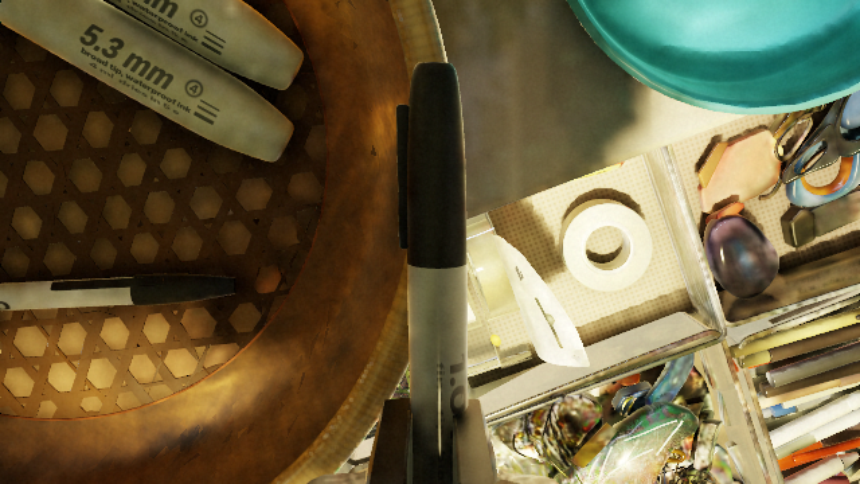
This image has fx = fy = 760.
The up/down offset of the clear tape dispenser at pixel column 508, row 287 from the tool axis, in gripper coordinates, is 1.3 in down.
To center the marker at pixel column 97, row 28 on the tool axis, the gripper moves 3.7 in left and 3.6 in up.
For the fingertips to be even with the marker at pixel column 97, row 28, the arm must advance 2.6 in.
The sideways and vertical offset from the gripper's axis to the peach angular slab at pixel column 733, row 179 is 6.9 in right and 0.7 in up.
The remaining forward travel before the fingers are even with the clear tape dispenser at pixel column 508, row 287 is 9.2 in.
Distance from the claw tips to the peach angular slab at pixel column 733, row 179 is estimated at 13.1 in.
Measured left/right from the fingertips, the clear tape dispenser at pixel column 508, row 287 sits 1.6 in right.
